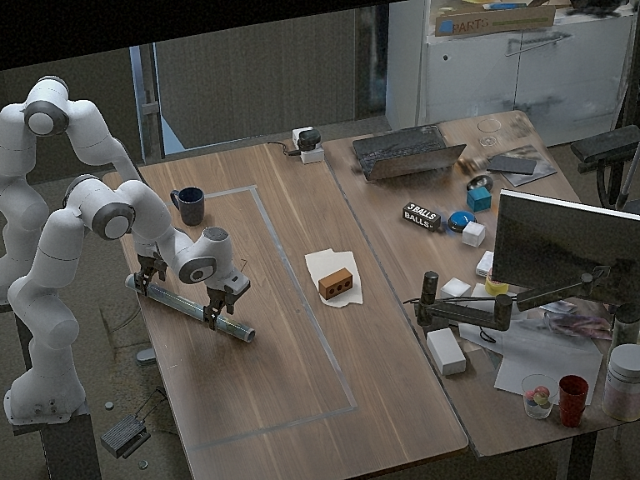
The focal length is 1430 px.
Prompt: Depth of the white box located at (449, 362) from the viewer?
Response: Close to 408 cm.

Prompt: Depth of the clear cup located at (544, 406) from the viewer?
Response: Close to 393 cm.

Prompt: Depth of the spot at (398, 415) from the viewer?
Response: Close to 393 cm.

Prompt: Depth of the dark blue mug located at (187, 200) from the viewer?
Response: Close to 456 cm.

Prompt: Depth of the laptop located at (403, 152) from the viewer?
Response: Close to 490 cm.

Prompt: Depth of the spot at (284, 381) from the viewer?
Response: Close to 403 cm.

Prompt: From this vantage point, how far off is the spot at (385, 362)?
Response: About 408 cm from the camera.

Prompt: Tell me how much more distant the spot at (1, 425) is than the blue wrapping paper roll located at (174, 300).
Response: It's 84 cm farther away.

